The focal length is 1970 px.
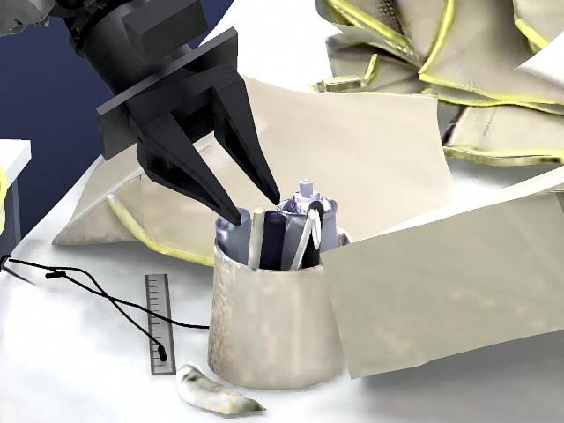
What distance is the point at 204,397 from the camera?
1.209m

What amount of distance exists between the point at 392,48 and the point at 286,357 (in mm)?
632

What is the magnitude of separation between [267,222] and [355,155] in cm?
38.1

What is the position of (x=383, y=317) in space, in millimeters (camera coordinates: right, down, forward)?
(60, 62, 1153)

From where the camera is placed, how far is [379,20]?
1799mm

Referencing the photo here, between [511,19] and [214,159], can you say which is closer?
[214,159]

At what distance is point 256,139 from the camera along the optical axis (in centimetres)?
121.0

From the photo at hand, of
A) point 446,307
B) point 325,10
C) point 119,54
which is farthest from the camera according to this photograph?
point 325,10

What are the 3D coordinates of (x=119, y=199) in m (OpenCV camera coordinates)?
(-0.118, -0.009, 1.425)

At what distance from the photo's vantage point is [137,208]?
55.86 inches

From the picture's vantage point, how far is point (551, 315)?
43.96 inches

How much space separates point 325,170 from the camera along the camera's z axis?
59.30 inches

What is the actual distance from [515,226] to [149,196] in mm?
406

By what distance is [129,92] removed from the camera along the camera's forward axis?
47.46 inches

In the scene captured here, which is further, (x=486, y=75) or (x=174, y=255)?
(x=486, y=75)

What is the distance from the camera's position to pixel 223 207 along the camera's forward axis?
1203 millimetres

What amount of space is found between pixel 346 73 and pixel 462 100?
0.155 meters
